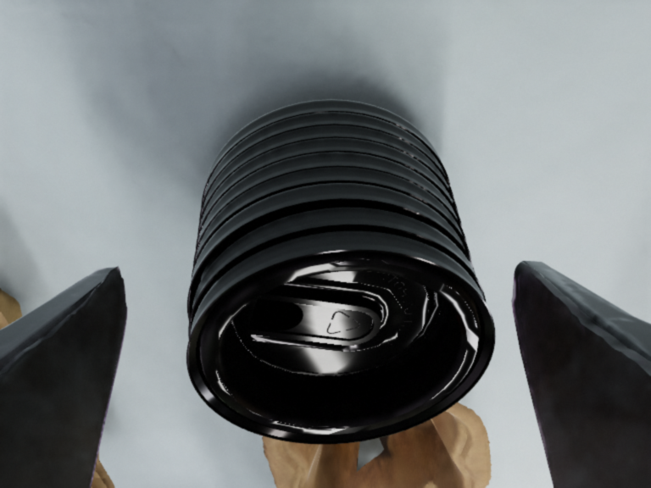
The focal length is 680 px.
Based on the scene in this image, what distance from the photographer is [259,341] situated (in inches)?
8.65

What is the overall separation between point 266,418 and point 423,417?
5.2cm

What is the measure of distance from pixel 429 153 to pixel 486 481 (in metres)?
0.189

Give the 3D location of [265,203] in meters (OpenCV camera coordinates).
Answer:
(-0.017, -0.011, 0.191)

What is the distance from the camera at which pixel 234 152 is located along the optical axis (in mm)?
222

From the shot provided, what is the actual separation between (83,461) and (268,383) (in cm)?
10.4

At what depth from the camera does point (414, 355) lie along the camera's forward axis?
0.232 metres

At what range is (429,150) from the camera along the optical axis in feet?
0.760

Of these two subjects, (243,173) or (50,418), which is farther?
(243,173)

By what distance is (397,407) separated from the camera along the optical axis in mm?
226

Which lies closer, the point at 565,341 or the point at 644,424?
the point at 644,424

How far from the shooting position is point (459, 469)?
340 mm

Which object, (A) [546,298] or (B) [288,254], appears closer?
(A) [546,298]

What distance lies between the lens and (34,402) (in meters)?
0.106

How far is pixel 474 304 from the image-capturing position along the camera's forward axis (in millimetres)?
197

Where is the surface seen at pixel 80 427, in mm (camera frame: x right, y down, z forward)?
(-45, 34, 127)

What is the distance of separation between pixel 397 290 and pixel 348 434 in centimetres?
5.8
